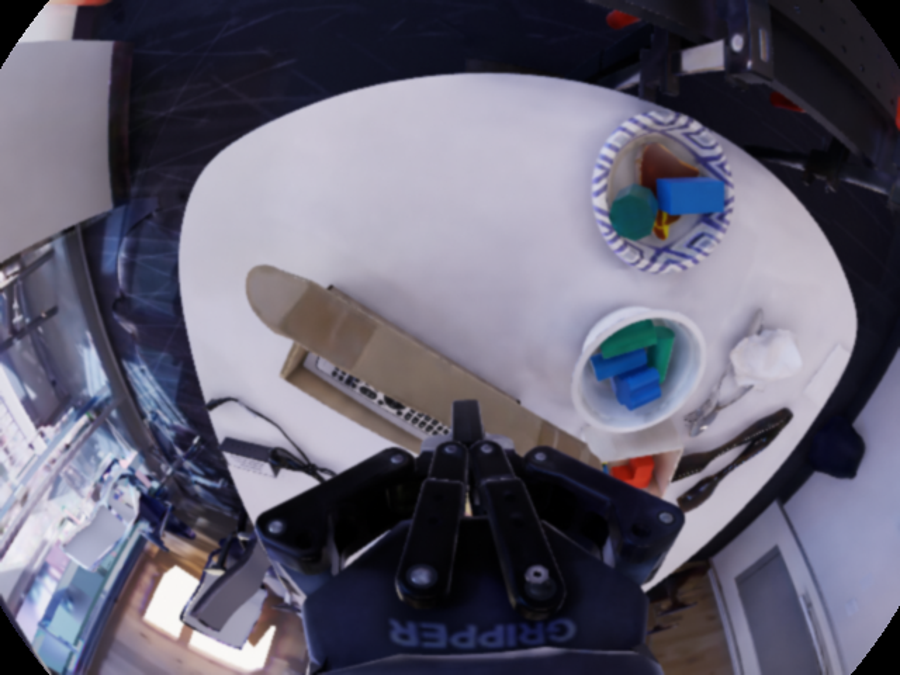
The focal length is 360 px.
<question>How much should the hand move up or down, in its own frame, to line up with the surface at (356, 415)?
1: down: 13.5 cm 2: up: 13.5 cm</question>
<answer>1</answer>
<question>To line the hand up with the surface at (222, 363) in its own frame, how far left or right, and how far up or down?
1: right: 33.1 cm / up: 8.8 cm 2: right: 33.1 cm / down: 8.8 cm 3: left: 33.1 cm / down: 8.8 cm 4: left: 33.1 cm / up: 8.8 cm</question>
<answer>3</answer>
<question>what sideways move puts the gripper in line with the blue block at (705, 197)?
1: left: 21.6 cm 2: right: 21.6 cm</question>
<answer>2</answer>
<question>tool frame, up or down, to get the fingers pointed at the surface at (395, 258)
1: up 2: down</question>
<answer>1</answer>
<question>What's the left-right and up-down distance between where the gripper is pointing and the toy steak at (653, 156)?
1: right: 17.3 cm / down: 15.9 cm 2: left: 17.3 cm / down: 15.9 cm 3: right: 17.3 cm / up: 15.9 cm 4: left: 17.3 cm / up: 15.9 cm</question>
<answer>3</answer>
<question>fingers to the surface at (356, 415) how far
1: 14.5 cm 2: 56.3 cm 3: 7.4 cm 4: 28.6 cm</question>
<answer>4</answer>
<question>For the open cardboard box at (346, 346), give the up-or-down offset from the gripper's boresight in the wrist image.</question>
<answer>up: 1.6 cm</answer>
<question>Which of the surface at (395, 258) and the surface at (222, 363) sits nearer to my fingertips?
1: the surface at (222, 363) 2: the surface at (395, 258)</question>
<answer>2</answer>
